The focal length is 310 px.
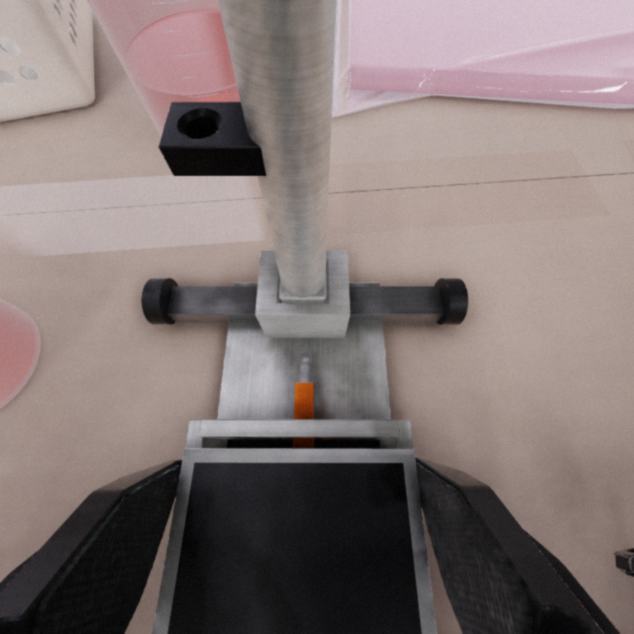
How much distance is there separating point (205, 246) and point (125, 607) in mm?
164

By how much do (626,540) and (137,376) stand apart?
9.18 inches

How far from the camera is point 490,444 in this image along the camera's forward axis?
146 mm

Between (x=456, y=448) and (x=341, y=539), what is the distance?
0.08 meters

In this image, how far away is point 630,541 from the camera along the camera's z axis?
13.1cm

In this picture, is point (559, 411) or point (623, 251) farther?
point (623, 251)

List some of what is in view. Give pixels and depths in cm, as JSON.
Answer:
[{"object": "pillar", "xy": [296, 123], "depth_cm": 6.0}, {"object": "long lever", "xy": [305, 408], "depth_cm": 12.8}]

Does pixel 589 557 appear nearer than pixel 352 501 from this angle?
No

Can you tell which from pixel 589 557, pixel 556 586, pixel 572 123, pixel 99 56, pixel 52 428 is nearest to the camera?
pixel 556 586

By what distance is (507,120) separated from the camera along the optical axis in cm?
23.2

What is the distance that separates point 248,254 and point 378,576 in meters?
0.16

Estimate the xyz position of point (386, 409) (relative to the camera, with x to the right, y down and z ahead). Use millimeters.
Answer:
(32, 43, 144)

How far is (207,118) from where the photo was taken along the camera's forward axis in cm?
7.2

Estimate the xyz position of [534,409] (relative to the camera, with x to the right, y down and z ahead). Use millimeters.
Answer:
(106, 45, 152)

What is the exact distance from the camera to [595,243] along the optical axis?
18.9 cm

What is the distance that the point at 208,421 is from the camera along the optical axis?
0.360 ft

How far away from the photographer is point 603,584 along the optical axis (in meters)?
0.12

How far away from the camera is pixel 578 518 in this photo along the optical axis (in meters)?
0.13
